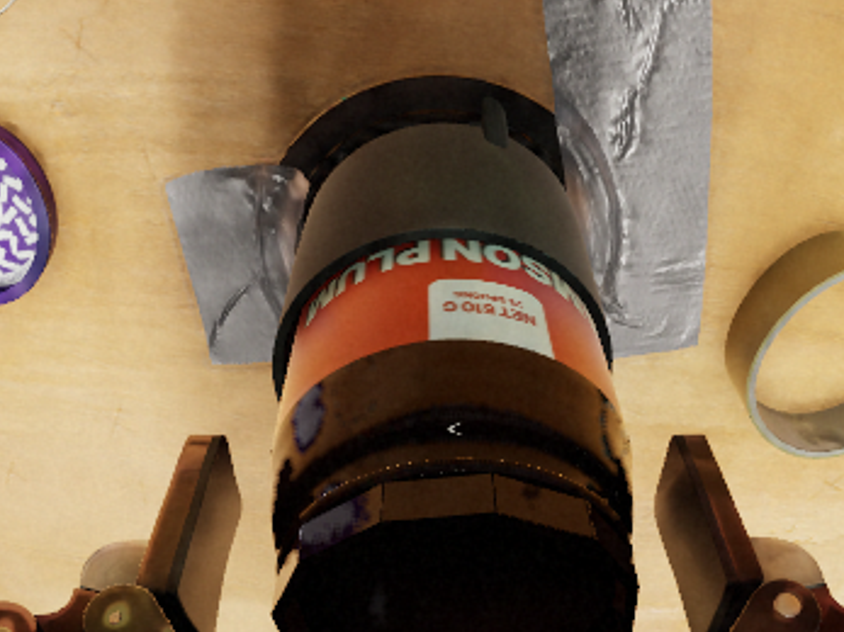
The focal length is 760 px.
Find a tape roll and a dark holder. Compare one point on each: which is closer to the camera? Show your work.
Tape roll: at (833, 426), depth ~ 25.5 cm
Dark holder: at (414, 142), depth ~ 18.9 cm
Comparison: 18.9 < 25.5
Answer: dark holder
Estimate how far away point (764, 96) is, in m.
0.20
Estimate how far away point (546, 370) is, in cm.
12.4
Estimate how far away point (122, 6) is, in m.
0.19
